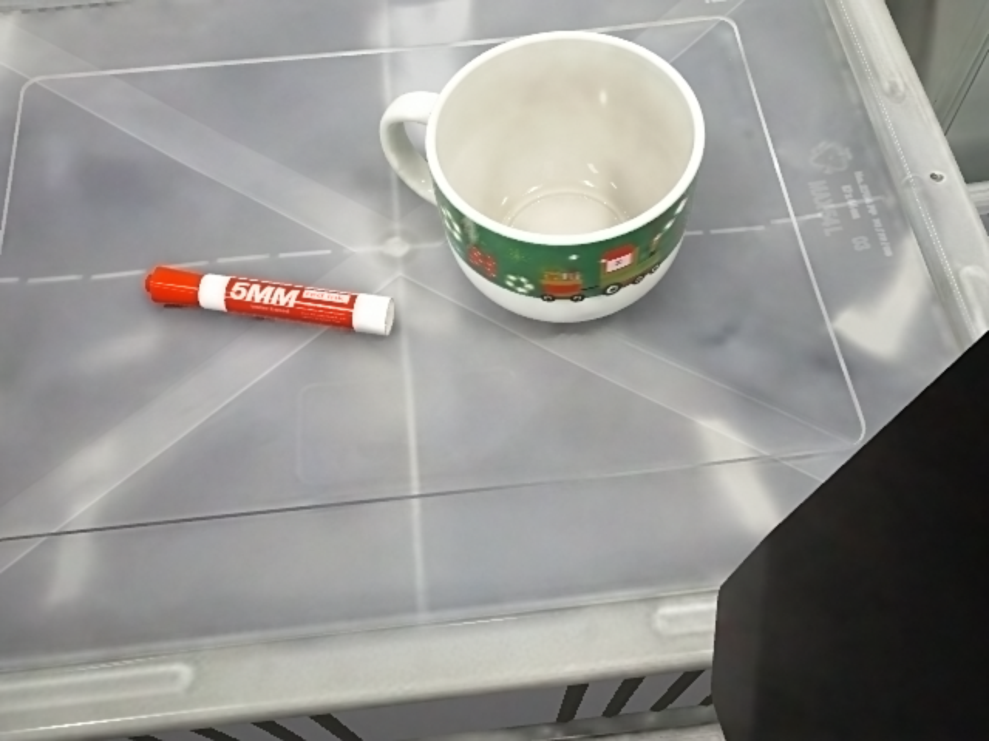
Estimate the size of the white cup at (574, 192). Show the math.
Actual size: about 13.2 cm
Edges: (499, 46), (631, 302)
Size in pixels = sqrt((631 - 499)^2 + (302 - 46)^2) = 288 px
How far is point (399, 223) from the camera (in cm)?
52.4
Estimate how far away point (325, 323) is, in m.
0.482
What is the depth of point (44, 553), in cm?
43.1
